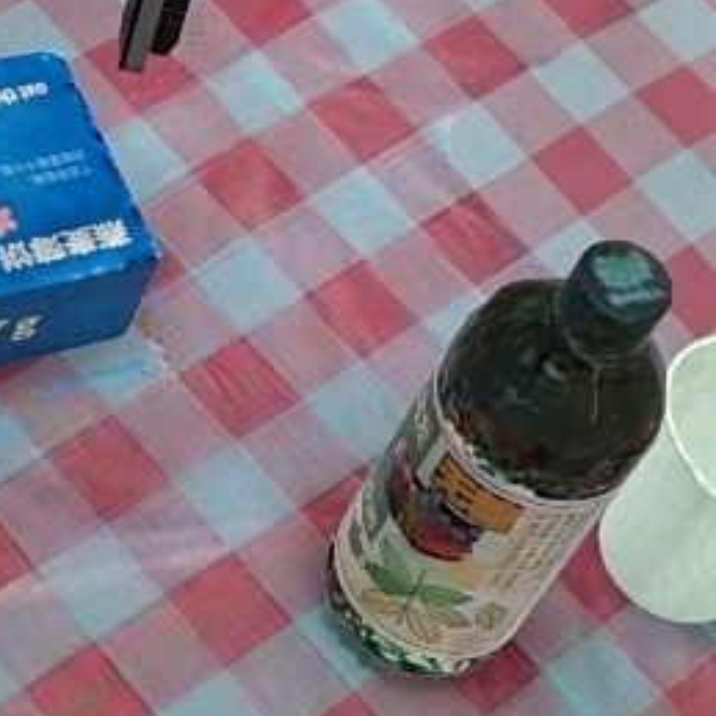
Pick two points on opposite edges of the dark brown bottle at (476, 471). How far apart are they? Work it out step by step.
True size ≈ 6.5 cm
Edges: (403, 419), (579, 544)
Size in the image = sqrt((579 - 403)^2 + (544 - 419)^2) = 216 px
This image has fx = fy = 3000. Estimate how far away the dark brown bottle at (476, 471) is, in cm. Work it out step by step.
Depth = focal length * true size / size in the image = 3000 * 6.5 / 216 = 90.3 cm
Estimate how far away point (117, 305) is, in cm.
101.2
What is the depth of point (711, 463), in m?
1.03
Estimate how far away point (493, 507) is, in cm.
88.8
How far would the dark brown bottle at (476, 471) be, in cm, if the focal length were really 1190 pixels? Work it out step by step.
Depth = focal length * true size / size in the image = 1190 * 6.5 / 216 = 35.8 cm
